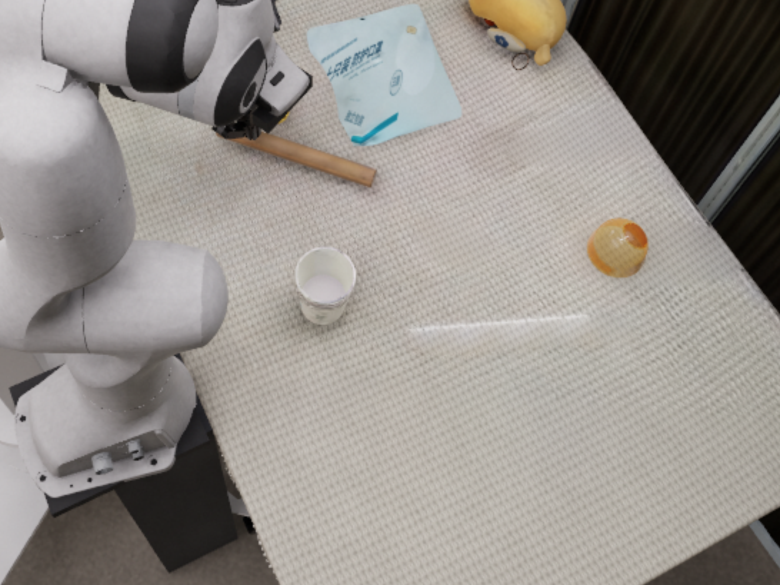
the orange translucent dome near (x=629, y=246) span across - 0.08 metres.
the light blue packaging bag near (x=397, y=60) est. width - 0.18 metres.
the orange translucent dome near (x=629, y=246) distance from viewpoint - 1.31 metres.
